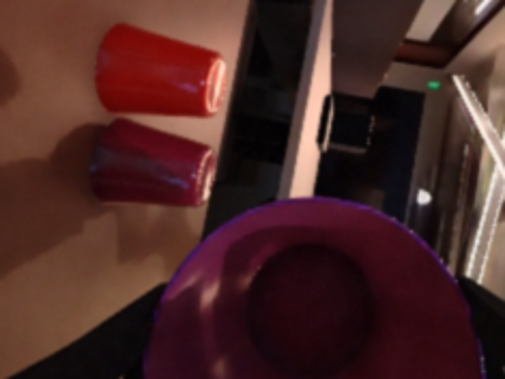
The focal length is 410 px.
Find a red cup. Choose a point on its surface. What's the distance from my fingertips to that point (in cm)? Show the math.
Where the fingertips would meet: pixel (312, 298), depth ≈ 11.0 cm
Red cup: pixel (190, 85), depth ≈ 30.9 cm
Ahead = object depth − fingertip depth = 30.9 − 11.0 = 19.9 cm
Right of the fingertips ≈ -9.0 cm
Down from the fingertips ≈ -8.7 cm
Straight-line distance = √(ahead² + right² + down²) = √(19.9² + (-9.0)² + (-8.7)²) = 23.5 cm
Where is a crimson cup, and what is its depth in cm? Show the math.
Position in the image: (164, 177)
Edges: (92, 153), (210, 192)
Span in pixels = √((210 − 92)² + (192 − 153)²) = 124 px
Physical span ≈ 9.8 cm
Distance from the camera = focal length × physical span ÷ span in pixels = 410 × 9.8 ÷ 124 = 32.4 cm
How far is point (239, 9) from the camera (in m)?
0.649
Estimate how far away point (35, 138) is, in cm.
25.8
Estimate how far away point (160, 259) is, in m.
0.502
